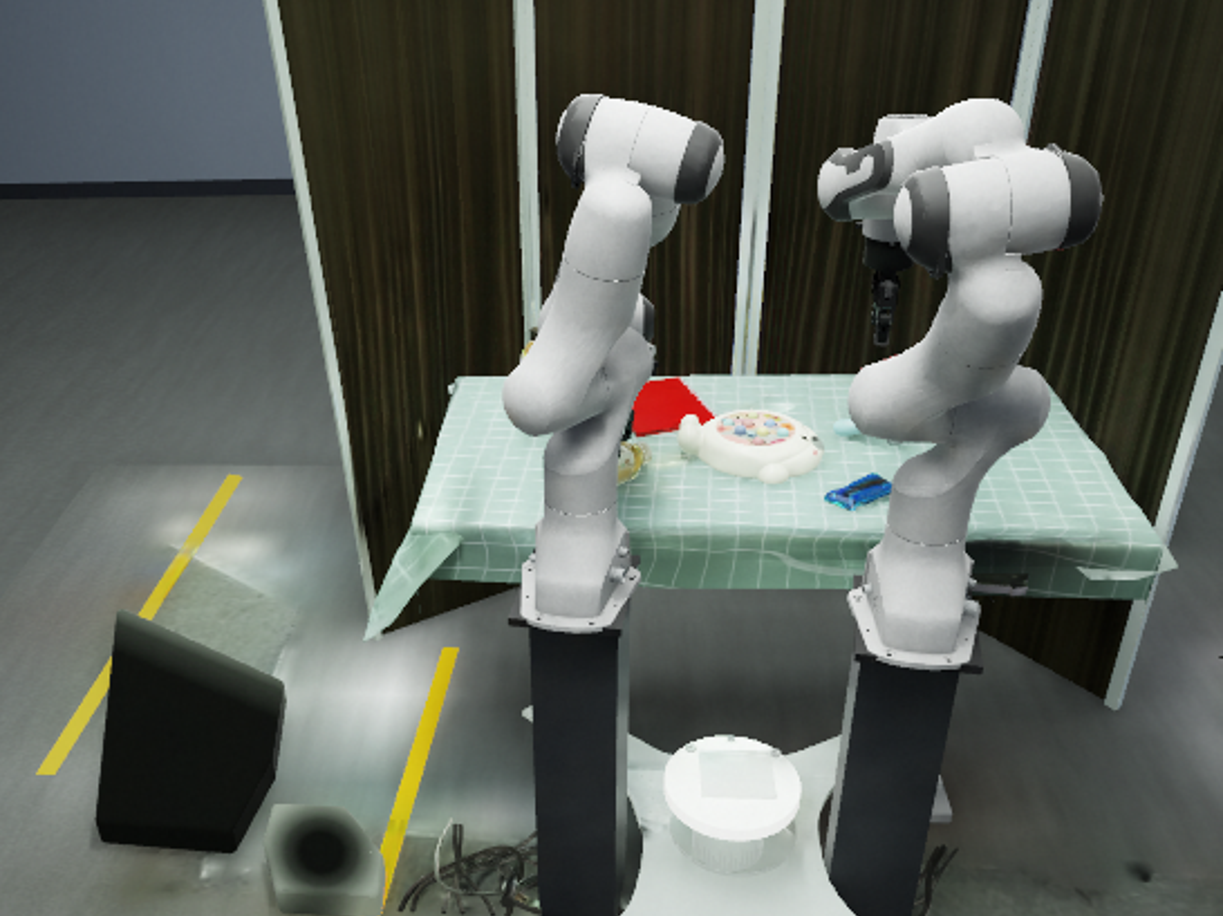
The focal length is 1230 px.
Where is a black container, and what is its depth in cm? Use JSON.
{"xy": [160, 769], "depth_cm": 254.5}
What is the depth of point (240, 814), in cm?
243.5
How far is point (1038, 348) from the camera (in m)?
2.56
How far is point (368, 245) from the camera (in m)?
2.52
